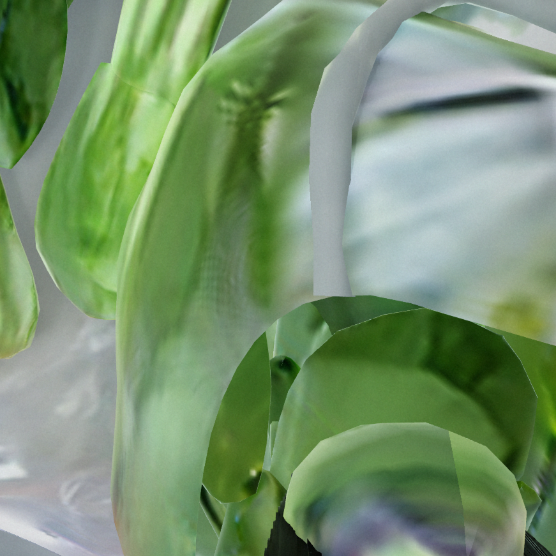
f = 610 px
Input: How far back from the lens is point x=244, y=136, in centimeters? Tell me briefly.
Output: The range from the camera to point x=244, y=136 is 9.5 cm.
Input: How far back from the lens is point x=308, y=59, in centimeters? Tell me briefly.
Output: The range from the camera to point x=308, y=59 is 9.8 cm.
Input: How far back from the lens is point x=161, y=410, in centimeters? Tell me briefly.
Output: The range from the camera to point x=161, y=410 is 11.3 cm.
